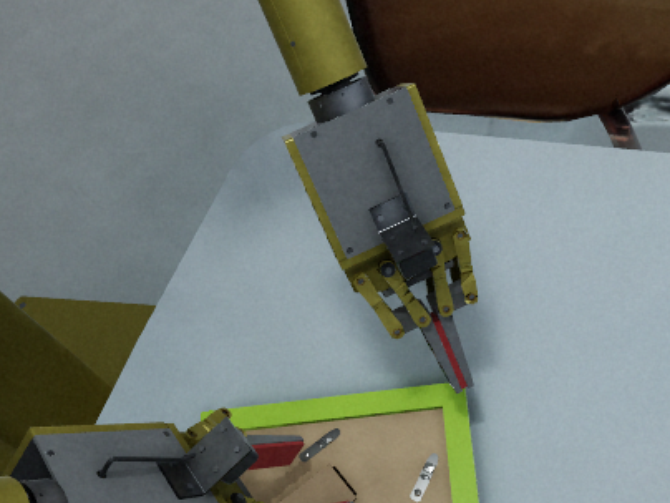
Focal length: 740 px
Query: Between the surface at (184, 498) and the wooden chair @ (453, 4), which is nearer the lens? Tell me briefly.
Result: The surface at (184, 498), it seems.
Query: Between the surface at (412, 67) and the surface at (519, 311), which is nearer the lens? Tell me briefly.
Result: The surface at (519, 311), it seems.
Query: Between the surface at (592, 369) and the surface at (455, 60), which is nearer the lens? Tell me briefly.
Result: The surface at (592, 369), it seems.
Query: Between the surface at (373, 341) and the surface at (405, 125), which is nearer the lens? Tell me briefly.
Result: The surface at (405, 125), it seems.
